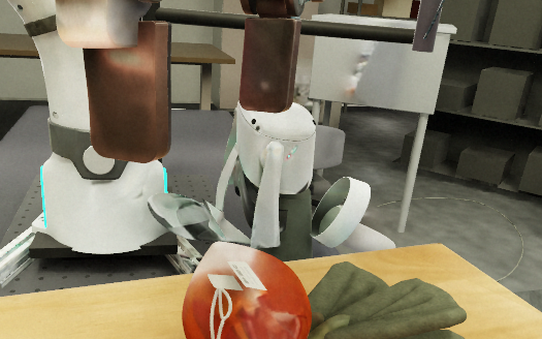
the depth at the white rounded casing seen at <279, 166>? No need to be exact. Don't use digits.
Fifty-three centimetres.

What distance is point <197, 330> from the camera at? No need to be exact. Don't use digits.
Twenty-seven centimetres.

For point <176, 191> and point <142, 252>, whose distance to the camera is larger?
Point <176, 191>.

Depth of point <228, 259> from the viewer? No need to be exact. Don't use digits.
Twenty-eight centimetres.

